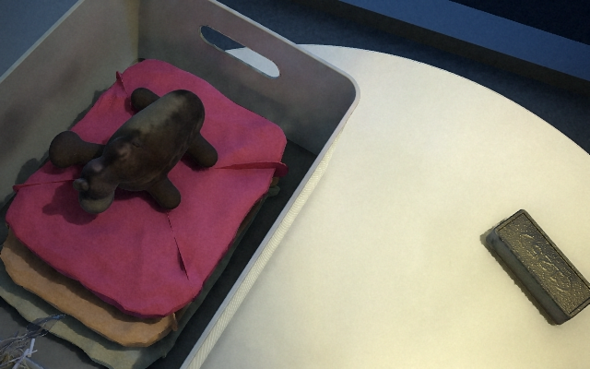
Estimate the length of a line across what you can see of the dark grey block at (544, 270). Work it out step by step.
Real size ~ 12.6 cm
Endpoints: (503, 221), (579, 312)
Size in the image = sqrt((579 - 503)**2 + (312 - 221)**2) = 119 px
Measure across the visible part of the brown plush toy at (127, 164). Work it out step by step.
Real size ~ 14.3 cm
Endpoints: (78, 193), (204, 120)
Size in the image = sqrt((204 - 78)**2 + (193 - 120)**2) = 146 px
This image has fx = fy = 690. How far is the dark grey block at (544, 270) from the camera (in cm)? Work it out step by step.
Depth = focal length * real size / size in the image = 690 * 12.6 / 119 = 73.1 cm
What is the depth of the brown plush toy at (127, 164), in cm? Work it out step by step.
Depth = focal length * real size / size in the image = 690 * 14.3 / 146 = 67.6 cm
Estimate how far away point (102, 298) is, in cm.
64.3
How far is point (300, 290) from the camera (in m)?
0.746
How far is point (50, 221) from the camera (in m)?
0.660
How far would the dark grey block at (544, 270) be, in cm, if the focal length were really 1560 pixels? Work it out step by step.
Depth = focal length * real size / size in the image = 1560 * 12.6 / 119 = 165.2 cm
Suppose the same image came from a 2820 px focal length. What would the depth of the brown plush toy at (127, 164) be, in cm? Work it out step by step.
Depth = focal length * real size / size in the image = 2820 * 14.3 / 146 = 276.2 cm
